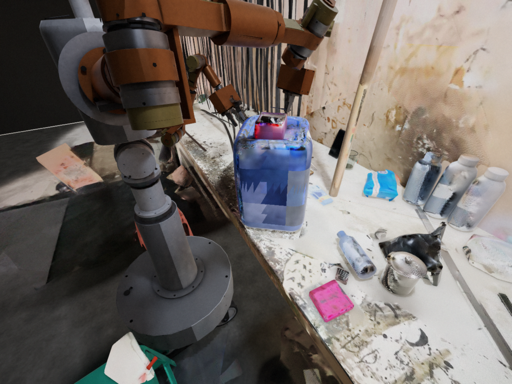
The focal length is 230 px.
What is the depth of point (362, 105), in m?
0.803
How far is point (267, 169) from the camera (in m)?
0.699
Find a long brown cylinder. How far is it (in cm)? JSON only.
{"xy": [349, 136], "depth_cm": 87.0}
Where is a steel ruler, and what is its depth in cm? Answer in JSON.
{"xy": [486, 327], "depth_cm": 58.4}
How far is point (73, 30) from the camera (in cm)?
45.2
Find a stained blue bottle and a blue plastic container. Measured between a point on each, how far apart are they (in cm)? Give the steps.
Stained blue bottle: pixel (357, 263), depth: about 68.9 cm
Blue plastic container: pixel (281, 173), depth: about 70.1 cm
Difference in the image plane: about 34.7 cm
Depth difference = 70.1 - 68.9 = 1.2 cm
Distance = sqrt(difference in the image plane^2 + depth difference^2) = sqrt(34.7^2 + 1.2^2) = 34.7 cm
